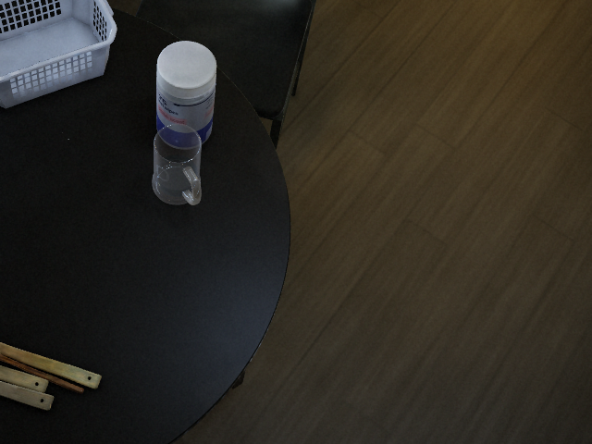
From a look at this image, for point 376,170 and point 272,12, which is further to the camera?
point 376,170

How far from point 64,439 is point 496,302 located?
4.741ft

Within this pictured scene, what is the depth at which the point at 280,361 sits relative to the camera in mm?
2378

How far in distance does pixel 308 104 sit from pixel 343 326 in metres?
0.737

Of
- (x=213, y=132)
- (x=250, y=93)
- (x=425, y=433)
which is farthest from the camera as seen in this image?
(x=425, y=433)

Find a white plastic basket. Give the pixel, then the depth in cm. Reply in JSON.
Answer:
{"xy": [55, 39], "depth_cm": 183.5}

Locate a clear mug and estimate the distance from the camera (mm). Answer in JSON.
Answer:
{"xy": [181, 156], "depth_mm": 1703}

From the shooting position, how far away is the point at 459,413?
7.804 feet

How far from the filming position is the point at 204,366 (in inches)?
61.51

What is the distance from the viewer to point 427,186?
106.10 inches

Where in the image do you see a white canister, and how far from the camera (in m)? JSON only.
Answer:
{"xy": [187, 89], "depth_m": 1.580}

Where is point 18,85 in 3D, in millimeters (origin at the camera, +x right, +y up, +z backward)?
(-533, 262, -1700)

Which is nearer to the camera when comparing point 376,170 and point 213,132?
point 213,132

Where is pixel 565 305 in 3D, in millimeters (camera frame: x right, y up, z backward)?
(782, -243, -2572)

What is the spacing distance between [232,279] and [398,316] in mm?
944

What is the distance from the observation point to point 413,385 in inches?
94.41

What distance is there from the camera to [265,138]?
1.797 meters

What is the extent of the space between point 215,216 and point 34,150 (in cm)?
37.4

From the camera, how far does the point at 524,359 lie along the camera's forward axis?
2.477 m

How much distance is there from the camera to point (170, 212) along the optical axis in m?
1.692
